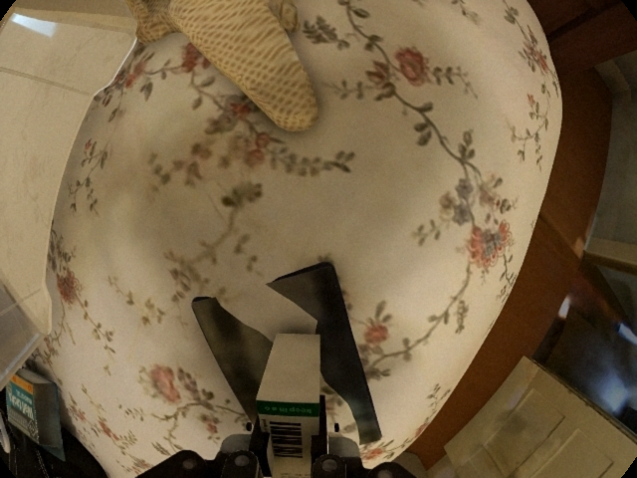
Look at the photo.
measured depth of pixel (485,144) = 5 inches.
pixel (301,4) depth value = 5 inches.
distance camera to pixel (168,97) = 5 inches.
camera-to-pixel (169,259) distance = 5 inches.
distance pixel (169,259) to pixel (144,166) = 2 inches.
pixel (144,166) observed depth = 5 inches.
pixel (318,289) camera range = 5 inches.
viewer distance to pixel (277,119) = 5 inches.
